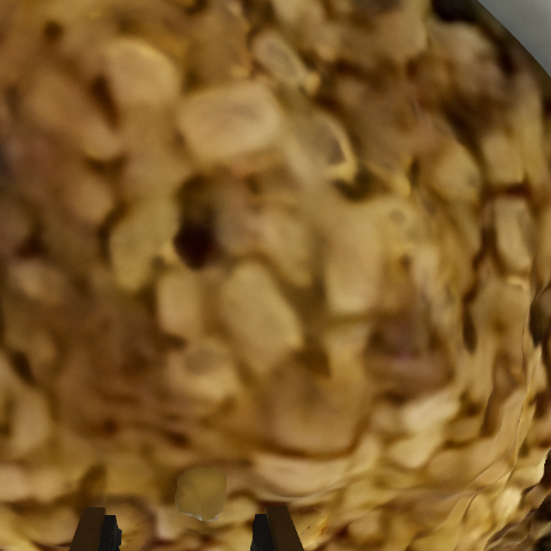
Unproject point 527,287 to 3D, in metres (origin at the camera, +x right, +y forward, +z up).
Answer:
(0.058, 0.109, -0.001)

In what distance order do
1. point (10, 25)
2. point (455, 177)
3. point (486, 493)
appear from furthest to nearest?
1. point (486, 493)
2. point (455, 177)
3. point (10, 25)

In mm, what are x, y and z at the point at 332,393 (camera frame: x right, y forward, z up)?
(10, 85, -20)

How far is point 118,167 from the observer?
0.08 metres

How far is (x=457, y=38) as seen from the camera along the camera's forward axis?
0.345 feet

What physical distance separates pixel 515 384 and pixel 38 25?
0.12 metres

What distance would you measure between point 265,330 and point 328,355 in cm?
1.1

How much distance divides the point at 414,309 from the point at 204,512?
2.25 inches

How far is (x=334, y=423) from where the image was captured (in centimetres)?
8.8

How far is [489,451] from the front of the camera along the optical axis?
10.5cm

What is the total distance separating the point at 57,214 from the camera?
0.08 m

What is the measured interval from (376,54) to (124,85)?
52 millimetres

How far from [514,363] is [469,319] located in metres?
0.02

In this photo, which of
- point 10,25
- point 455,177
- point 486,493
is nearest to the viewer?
point 10,25

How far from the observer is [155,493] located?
96mm

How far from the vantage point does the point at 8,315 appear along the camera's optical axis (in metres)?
0.09

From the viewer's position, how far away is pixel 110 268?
0.08 m

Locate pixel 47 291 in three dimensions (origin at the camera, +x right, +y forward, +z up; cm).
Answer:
(-4.2, 8.8, -0.2)

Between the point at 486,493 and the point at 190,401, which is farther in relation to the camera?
the point at 486,493

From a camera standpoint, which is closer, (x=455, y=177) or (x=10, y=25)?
(x=10, y=25)

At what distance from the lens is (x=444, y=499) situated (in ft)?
0.37

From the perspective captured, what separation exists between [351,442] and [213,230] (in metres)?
0.05

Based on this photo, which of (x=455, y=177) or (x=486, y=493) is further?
(x=486, y=493)
